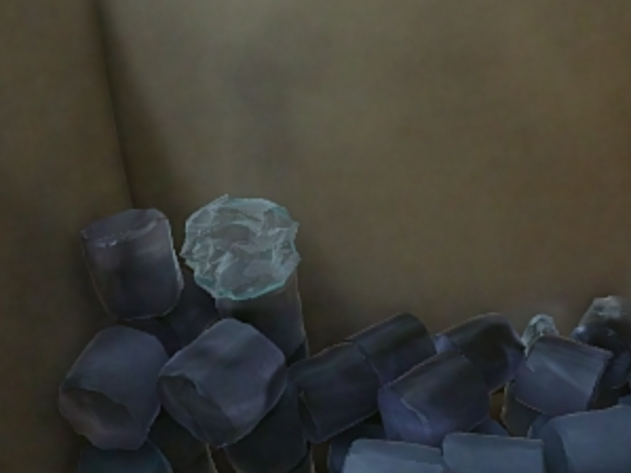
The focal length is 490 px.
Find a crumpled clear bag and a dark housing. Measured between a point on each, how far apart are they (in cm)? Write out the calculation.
Crumpled clear bag: pixel (224, 262), depth ≈ 28.6 cm
Dark housing: pixel (332, 383), depth ≈ 29.8 cm
Difference across the image ≈ 10.1 cm
Depth difference = 29.8 - 28.6 = 1.2 cm
Distance = √(difference across the image² + depth difference²) = √(10.1² + 1.2²) = 10.2 cm
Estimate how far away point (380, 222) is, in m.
0.346
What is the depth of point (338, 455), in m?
0.297
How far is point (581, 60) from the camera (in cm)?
28.6
